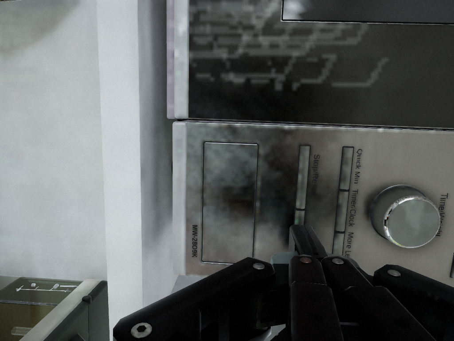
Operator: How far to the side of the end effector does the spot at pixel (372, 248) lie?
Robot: Right by 4.0 centimeters.
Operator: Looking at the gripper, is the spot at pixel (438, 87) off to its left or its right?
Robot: Right.
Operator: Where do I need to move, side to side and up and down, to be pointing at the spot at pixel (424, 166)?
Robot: Right by 6.2 centimeters / up by 3.9 centimeters.
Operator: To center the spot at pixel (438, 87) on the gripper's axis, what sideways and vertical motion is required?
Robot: Right by 6.4 centimeters / up by 7.7 centimeters.
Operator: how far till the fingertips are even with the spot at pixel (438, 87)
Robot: 1.0 centimeters.
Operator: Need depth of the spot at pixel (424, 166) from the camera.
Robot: 16.2 centimeters.
